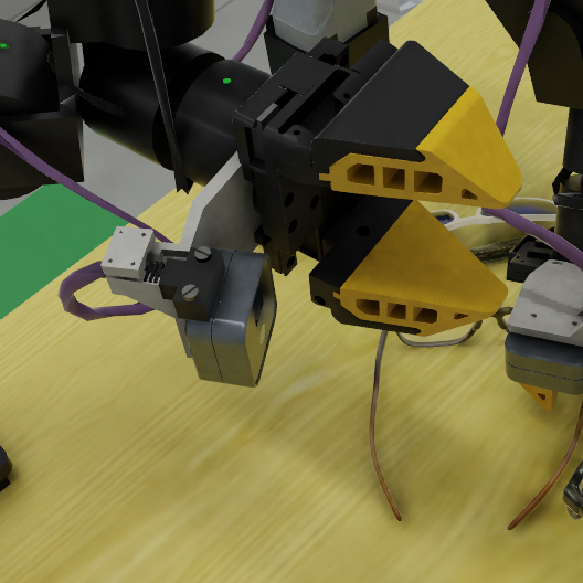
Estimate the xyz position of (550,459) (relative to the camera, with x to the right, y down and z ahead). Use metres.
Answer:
(0.155, 0.101, 0.611)

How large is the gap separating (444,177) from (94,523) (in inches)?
15.81

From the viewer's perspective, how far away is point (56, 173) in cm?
39.9

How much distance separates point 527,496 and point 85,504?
28.4 cm

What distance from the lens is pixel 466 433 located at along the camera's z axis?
0.63m

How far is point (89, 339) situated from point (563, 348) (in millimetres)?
385

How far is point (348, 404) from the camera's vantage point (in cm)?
66.5

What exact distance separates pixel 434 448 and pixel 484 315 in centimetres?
25.3

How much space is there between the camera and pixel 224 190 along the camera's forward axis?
37.2 cm

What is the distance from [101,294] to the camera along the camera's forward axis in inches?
30.90

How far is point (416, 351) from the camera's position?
2.249 feet

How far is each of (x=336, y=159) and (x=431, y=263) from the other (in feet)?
0.28

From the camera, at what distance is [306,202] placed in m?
0.39

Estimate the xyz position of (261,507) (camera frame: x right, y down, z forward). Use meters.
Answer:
(-0.020, 0.138, 0.622)

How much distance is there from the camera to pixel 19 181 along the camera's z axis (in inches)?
16.24

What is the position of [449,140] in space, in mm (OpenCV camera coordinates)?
(53, -51, 331)

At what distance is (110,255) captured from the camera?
34.7cm

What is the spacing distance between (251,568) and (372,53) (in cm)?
35.1
